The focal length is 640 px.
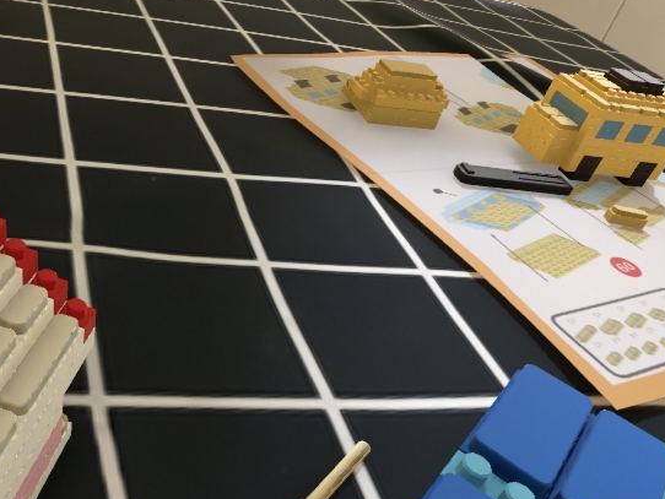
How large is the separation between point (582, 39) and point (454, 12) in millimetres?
87

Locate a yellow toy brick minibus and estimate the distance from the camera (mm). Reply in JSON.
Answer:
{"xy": [622, 144], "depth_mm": 239}

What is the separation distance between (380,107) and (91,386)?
159mm

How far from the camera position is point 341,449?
0.111 m

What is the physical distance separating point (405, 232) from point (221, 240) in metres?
0.055

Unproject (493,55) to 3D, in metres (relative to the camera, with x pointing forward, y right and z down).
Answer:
(0.340, 0.075, -0.092)

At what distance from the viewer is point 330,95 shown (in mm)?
251

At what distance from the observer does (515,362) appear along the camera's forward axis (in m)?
0.148

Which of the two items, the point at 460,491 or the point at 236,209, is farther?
the point at 236,209

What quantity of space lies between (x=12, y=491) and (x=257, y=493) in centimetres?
3.9

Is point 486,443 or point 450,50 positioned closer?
point 486,443

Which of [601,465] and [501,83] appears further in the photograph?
[501,83]

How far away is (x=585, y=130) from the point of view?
0.232m

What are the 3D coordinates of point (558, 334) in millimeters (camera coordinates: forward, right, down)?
(158, 51, 20)

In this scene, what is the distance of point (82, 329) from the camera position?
72mm

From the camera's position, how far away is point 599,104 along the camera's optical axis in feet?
0.751

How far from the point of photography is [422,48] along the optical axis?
0.343m

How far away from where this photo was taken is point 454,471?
5.5 centimetres

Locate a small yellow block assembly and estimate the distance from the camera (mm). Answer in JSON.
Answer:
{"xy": [401, 117], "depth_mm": 240}
